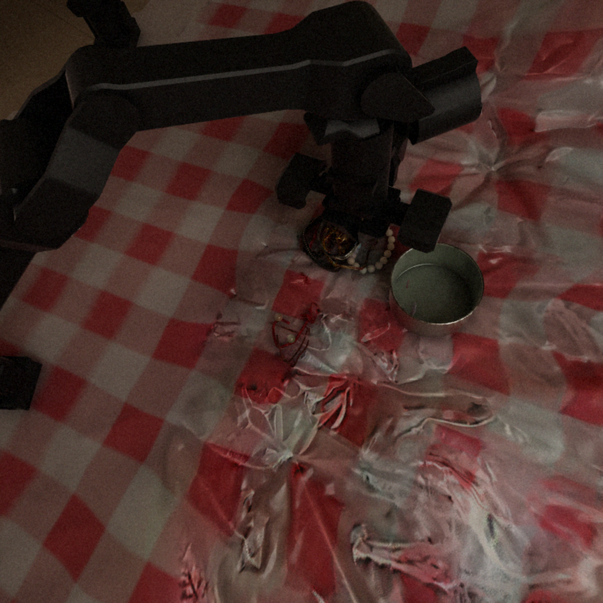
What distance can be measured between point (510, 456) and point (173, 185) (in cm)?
56.5

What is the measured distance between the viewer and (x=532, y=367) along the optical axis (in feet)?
1.627

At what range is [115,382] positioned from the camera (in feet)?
1.808

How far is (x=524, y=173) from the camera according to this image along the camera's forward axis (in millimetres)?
592

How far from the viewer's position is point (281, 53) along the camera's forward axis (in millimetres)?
299

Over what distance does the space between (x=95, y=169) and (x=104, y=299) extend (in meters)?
0.348

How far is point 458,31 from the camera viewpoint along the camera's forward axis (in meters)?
0.649

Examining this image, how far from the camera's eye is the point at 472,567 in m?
0.428

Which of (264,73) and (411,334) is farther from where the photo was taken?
(411,334)

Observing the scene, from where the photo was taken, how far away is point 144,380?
1.801 ft

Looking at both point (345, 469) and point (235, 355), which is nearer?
point (345, 469)

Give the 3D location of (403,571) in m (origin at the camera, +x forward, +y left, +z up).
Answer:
(0.434, -0.100, -0.264)

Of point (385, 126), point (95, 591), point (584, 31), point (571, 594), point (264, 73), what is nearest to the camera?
point (264, 73)

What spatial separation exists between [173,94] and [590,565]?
0.536 meters

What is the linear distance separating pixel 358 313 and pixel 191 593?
1.144 ft

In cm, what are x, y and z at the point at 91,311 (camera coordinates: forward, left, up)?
(60.2, 28.4, -1.3)

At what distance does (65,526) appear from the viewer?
494 millimetres

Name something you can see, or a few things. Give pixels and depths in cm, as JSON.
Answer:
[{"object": "open metal tin", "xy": [444, 274], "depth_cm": 54.8}, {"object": "black studded bracelet", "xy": [327, 268], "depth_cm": 56.6}]
